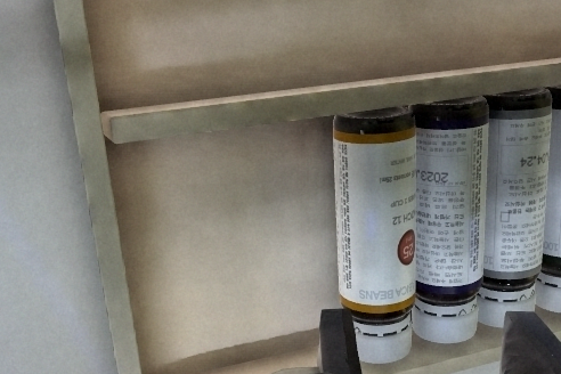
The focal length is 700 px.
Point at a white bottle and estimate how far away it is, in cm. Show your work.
Location: (374, 260)
Opposite edges: (336, 214), (415, 214)
Size in the image = 415 - 336 = 79 px
Actual size ≈ 2.4 cm
Distance = focal length · actual size / size in the image = 700 · 2.4 / 79 = 21.3 cm
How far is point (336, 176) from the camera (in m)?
0.207
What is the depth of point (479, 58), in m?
0.227
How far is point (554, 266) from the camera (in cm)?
24.0
